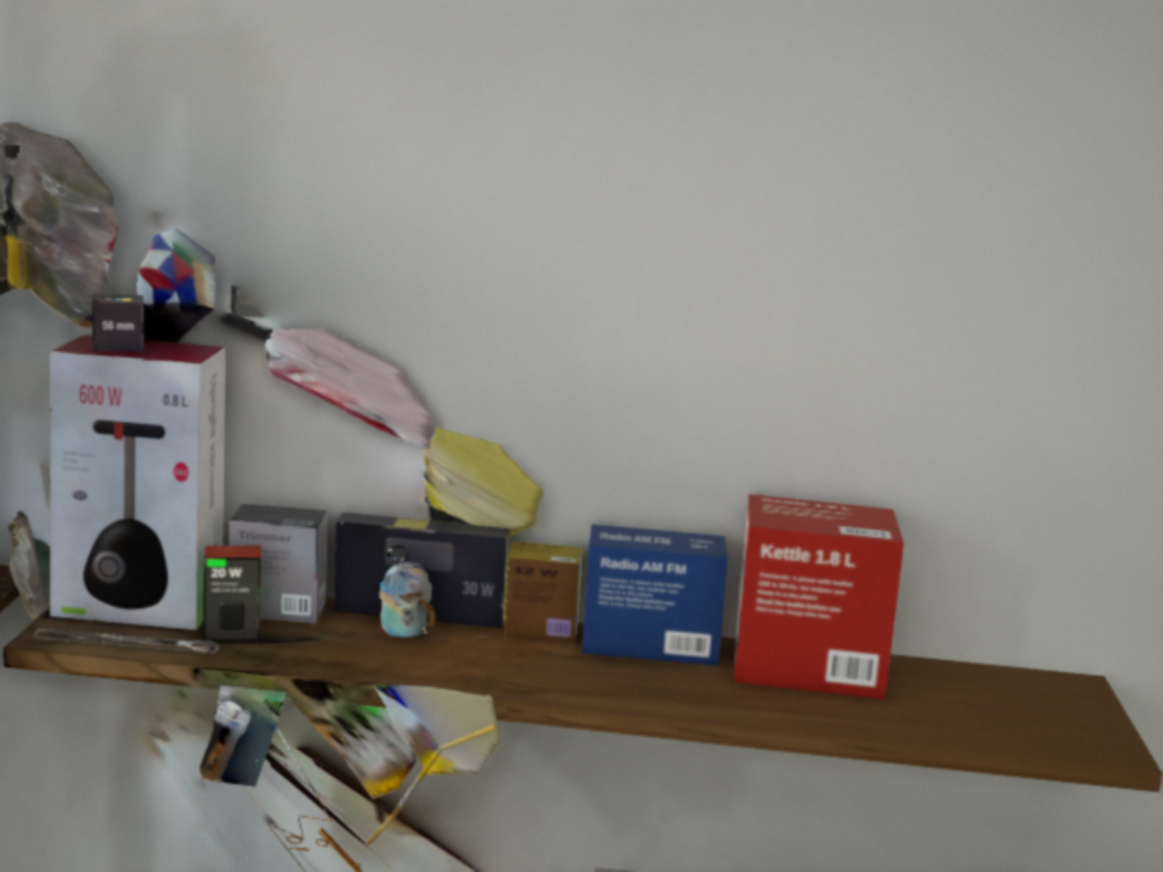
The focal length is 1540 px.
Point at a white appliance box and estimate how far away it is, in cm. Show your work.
Location: (149, 423)
Edges: (134, 623), (138, 351)
Span in the image = sqrt((138 - 134)**2 + (623 - 351)**2) = 272 px
True span ~ 35.2 cm
Depth = focal length * true span / span in the image = 1540 * 35.2 / 272 = 199.3 cm
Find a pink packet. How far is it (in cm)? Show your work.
Location: (342, 383)
Edges: (269, 338), (433, 420)
Span in the image = sqrt((433 - 269)**2 + (420 - 338)**2) = 183 px
True span ~ 23.9 cm
Depth = focal length * true span / span in the image = 1540 * 23.9 / 183 = 201.1 cm
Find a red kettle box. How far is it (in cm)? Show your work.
Location: (804, 585)
Edges: (808, 690), (827, 502)
Span in the image = sqrt((827 - 808)**2 + (690 - 502)**2) = 189 px
True span ~ 24.2 cm
Depth = focal length * true span / span in the image = 1540 * 24.2 / 189 = 197.2 cm
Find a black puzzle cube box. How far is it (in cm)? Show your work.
Location: (112, 323)
Edges: (118, 295), (118, 350)
Span in the image = 350 - 295 = 55 px
True span ~ 7.0 cm
Depth = focal length * true span / span in the image = 1540 * 7.0 / 55 = 196.0 cm
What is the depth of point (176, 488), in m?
1.944
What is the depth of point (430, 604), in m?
2.059
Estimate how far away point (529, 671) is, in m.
1.938
